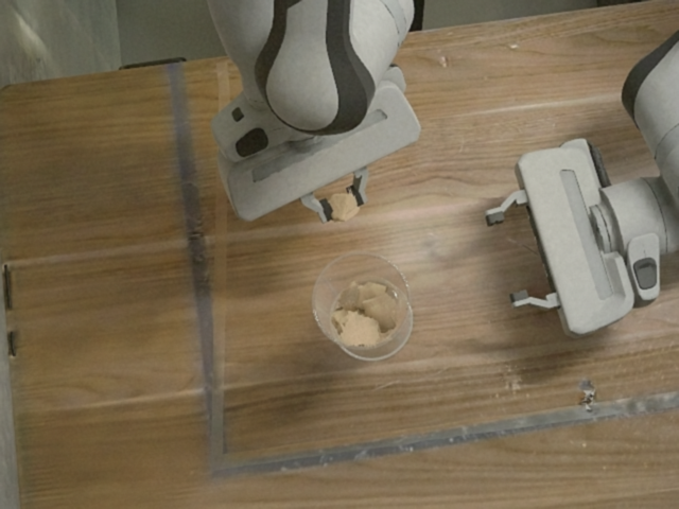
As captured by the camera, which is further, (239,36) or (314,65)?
(239,36)

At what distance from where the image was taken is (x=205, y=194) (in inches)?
58.00

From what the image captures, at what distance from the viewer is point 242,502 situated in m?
1.408

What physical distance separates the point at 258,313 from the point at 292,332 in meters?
0.045

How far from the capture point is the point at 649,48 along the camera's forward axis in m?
1.488

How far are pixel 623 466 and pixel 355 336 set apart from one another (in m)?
0.373

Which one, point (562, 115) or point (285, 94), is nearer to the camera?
point (285, 94)

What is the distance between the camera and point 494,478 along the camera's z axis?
140.4cm

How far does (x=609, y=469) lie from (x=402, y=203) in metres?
0.379

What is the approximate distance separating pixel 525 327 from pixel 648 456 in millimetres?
196

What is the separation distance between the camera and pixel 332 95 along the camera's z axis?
1018 mm

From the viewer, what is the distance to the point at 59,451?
1.425 meters

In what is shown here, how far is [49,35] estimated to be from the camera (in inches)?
72.91

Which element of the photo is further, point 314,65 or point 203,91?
point 203,91

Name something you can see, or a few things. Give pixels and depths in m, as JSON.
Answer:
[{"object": "clear cup", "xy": [327, 286], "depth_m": 1.239}]

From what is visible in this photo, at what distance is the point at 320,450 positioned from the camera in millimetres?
1415

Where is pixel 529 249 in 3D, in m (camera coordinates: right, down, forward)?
(0.218, -0.005, 1.449)

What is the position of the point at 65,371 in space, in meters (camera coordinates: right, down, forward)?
(-0.313, 0.134, 1.441)
